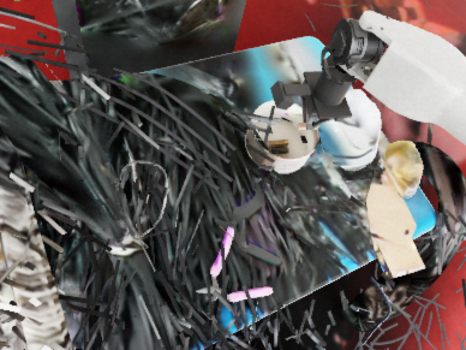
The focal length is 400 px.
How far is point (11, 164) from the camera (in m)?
0.64
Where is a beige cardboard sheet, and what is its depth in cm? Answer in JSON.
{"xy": [387, 220], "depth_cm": 89.6}
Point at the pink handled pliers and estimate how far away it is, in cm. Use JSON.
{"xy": [217, 264], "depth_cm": 73.1}
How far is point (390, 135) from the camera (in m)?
1.68
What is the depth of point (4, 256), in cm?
59.0
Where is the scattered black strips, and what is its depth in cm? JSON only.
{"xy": [408, 290], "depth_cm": 108.9}
